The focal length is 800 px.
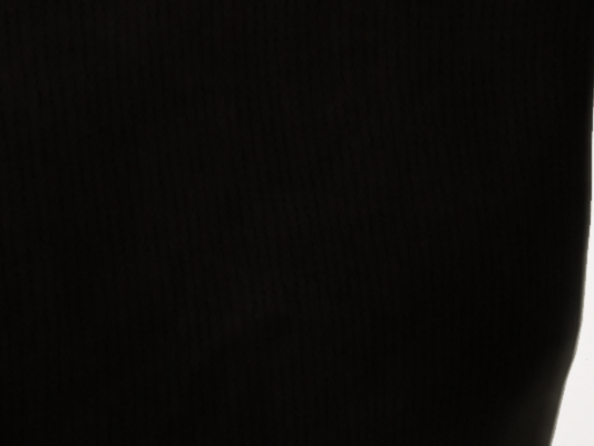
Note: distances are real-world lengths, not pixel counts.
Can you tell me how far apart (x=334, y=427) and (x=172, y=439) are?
14 mm

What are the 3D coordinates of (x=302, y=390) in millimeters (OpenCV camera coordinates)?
(0, 14, 65)

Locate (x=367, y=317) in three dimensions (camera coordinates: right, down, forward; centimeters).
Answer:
(0.6, 0.8, 6.5)

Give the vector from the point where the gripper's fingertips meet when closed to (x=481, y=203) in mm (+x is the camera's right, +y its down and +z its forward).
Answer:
(8, -15, -14)

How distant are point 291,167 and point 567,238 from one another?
0.026 m

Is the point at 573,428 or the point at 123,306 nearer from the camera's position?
the point at 123,306

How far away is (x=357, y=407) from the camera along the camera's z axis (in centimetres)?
6.8

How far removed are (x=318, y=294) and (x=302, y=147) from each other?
0.012 metres

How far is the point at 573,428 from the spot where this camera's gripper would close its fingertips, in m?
0.514

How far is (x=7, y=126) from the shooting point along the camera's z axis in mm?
57

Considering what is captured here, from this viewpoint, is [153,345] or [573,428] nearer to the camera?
[153,345]

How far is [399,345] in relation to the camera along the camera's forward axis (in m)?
0.067

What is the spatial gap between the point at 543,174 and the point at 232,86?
0.087ft

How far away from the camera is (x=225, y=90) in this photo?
0.060m

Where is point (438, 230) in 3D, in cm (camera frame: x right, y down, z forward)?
(1.1, 0.1, 6.5)

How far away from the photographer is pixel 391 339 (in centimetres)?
6.7

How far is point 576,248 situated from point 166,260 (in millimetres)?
36

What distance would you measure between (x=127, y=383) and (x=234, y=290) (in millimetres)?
11

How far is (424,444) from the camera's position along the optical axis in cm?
7.2

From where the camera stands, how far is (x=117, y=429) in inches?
2.43

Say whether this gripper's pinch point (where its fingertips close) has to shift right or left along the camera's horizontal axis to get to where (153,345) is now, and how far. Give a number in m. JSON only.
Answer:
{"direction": "left", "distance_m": 0.018}

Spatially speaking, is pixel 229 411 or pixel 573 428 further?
pixel 573 428

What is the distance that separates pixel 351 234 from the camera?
0.063 meters

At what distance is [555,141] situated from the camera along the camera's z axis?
6.5 cm

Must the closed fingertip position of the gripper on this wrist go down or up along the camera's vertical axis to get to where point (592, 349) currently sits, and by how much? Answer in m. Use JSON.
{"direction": "down", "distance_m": 0.071}
